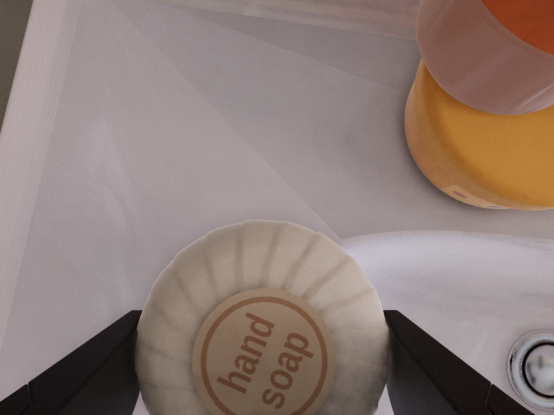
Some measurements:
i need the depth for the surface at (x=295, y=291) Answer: It's about 0.094 m away.
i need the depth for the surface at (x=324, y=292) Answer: It's about 0.095 m away.
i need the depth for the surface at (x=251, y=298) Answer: It's about 0.092 m away.
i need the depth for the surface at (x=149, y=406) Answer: It's about 0.096 m away.
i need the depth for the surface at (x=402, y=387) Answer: It's about 0.098 m away.
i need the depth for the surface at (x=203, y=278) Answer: It's about 0.095 m away.
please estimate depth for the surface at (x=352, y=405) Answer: The surface at (x=352, y=405) sits about 0.093 m away.
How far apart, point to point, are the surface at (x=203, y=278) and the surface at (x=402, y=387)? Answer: Approximately 0.050 m.
